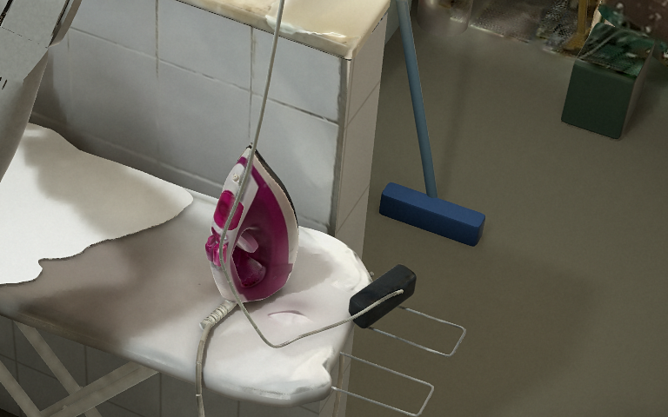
Which of these is closer to the viewer: the thin grey cord at (228, 221) or the spot at (257, 346)? The thin grey cord at (228, 221).
What's the camera depth reading for the spot at (164, 87) in centimeters? Roughly is fine. Don't use digits. Two hundred fifty-eight centimetres.
Identify the one closer to the camera: the beige cord at (199, 352) or the spot at (56, 367). The beige cord at (199, 352).
Say the depth of the spot at (123, 62). Use centimeters. Roughly is fine. Don't use digits. Two hundred fifty-nine centimetres.
For this image, determine the depth of the spot at (255, 109). Use centimeters. Roughly is fine. Don't use digits. Two hundred fifty-two centimetres.
How far away does the spot at (221, 86) sit from the point where this was shot in centimeters? Roughly is fine. Don't use digits. Two hundred fifty-two centimetres.
Camera distance of the spot at (14, 284) in centimeters? Roughly is fine. Don't use digits. Two hundred thirty-eight centimetres.
